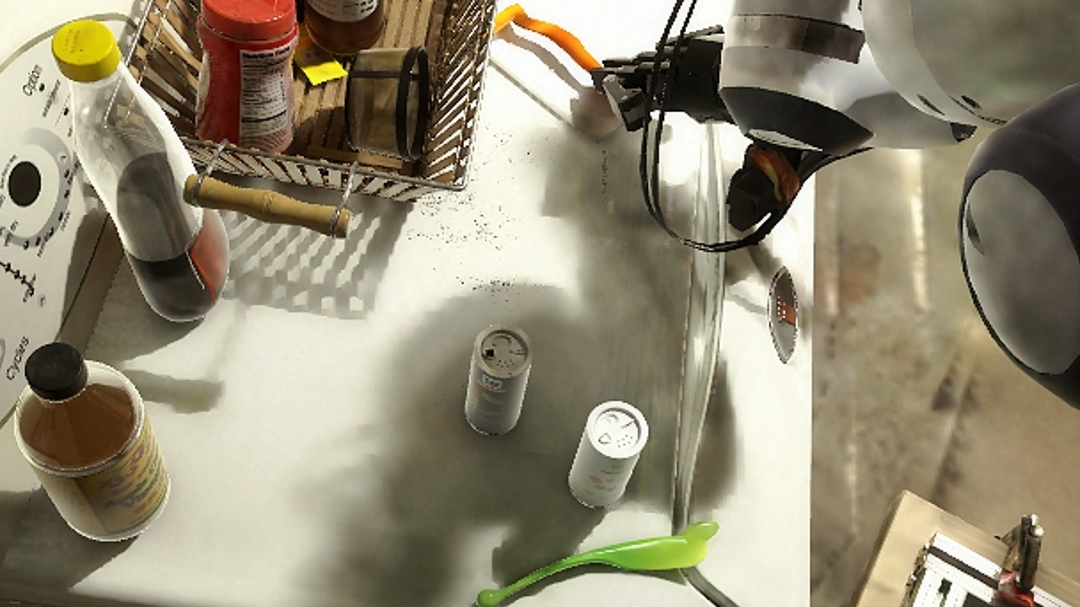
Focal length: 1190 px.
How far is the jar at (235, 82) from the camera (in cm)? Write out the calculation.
Real span ~ 6.9 cm
Opposite edges: (199, 81), (294, 84)
Span in pixels = sqrt((294 - 199)**2 + (84 - 81)**2) = 95 px
Distance from the camera = focal length * real span / span in pixels = 1190 * 6.9 / 95 = 86.4 cm
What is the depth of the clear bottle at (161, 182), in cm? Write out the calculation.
Real span ~ 6.4 cm
Opposite edges: (106, 209), (193, 168)
Span in pixels = sqrt((193 - 106)**2 + (209 - 168)**2) = 96 px
Distance from the camera = focal length * real span / span in pixels = 1190 * 6.4 / 96 = 79.3 cm
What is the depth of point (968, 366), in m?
2.062
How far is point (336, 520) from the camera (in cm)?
81.4
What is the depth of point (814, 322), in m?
2.057
